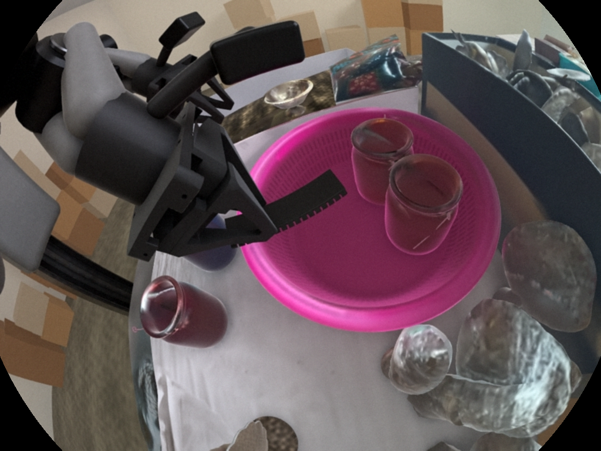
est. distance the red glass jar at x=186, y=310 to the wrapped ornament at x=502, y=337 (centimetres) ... 28.8
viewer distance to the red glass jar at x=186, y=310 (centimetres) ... 21.2
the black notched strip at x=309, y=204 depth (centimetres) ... 18.7
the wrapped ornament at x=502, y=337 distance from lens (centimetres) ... 9.8
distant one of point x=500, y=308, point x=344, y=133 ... point x=344, y=133
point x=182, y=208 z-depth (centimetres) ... 9.0
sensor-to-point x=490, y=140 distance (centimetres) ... 17.9
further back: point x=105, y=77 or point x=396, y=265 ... point x=396, y=265
